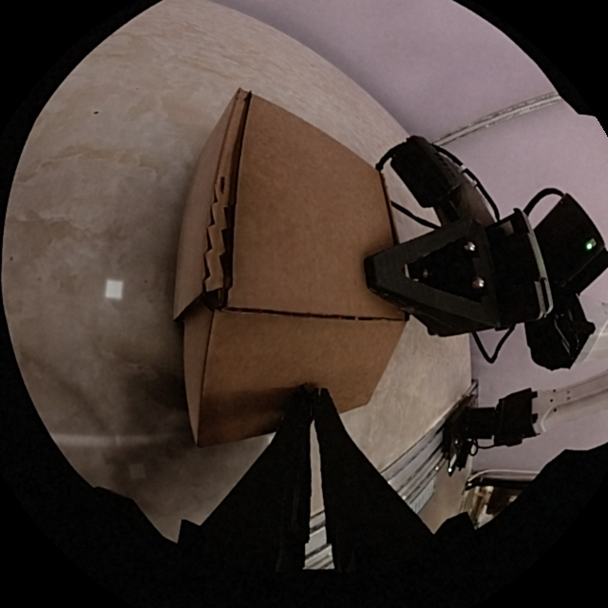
Has the brown cardboard box located at (280, 290) got more than 4 centimeters of space between it and the camera?
A: No
B: Yes
Answer:
B
How far from the camera would you say the surface at (397, 96) is?
A: 86 centimeters
B: 170 centimeters
C: 44 centimeters
Answer:
C
How far apart are the surface at (521, 247) and the brown cardboard box located at (280, 290) in real space, point to point?
A: 8 centimeters
B: 37 centimeters
C: 13 centimeters
D: 22 centimeters
Answer:
C
Which is more close to camera, the surface at (166, 486) or the surface at (468, 370)?
A: the surface at (166, 486)
B: the surface at (468, 370)
Answer:
A
how about the surface at (113, 196), is it farther than 3.7 centimeters from the camera
A: No
B: Yes
Answer:
B
Less than 19 centimeters from the camera: is that where the surface at (521, 247) is?
A: Yes
B: No
Answer:
A
hey which is further back, the surface at (359, 83) or the surface at (293, 347)
A: the surface at (359, 83)
B: the surface at (293, 347)
Answer:
A
